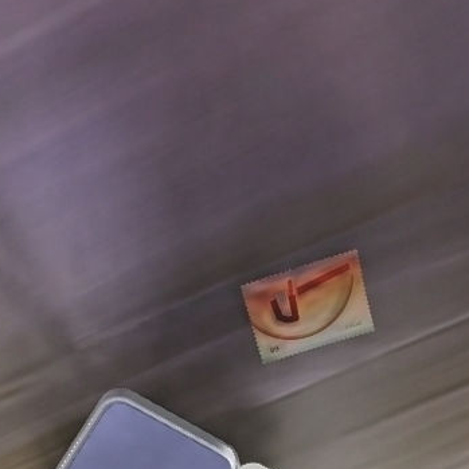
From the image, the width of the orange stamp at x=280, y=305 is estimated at 39 mm.
